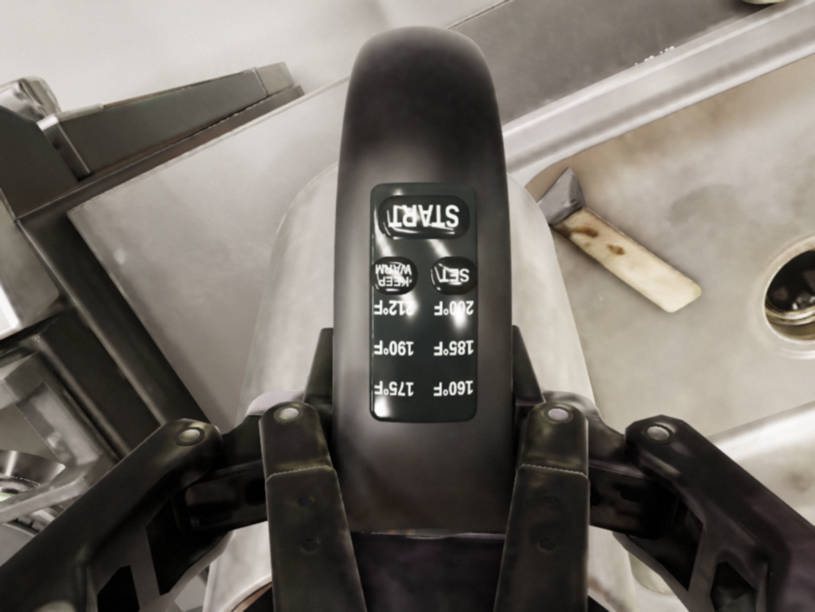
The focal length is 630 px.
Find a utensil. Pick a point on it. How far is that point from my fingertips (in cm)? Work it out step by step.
Where the fingertips would meet: at (418, 356), depth ≈ 17.4 cm
Utensil: at (561, 203), depth ≈ 49.1 cm
Ahead = object depth - fingertip depth = 49.1 - 17.4 = 31.7 cm
Right of the fingertips ≈ 11.6 cm
Down from the fingertips ≈ -9.3 cm
Total distance = √(ahead² + right² + down²) = √(31.7² + 11.6² + (-9.3)²) = 35.0 cm
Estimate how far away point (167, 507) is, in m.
0.129
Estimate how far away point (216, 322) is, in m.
0.402
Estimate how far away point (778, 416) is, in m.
0.576
